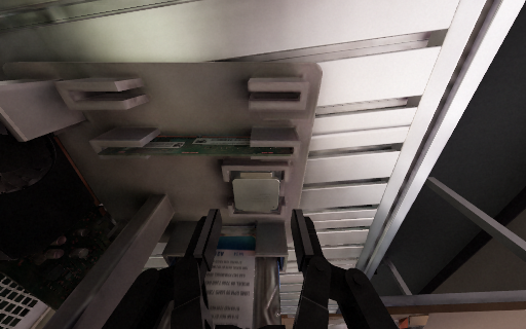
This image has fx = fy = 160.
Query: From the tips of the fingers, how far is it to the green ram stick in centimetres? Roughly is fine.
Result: ~9 centimetres
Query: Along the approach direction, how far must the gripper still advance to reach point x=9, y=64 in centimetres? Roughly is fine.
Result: ~4 centimetres
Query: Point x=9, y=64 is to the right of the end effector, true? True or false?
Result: False
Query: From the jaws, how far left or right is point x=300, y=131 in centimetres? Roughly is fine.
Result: 4 centimetres to the right
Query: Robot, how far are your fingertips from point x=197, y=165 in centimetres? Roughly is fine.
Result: ~7 centimetres
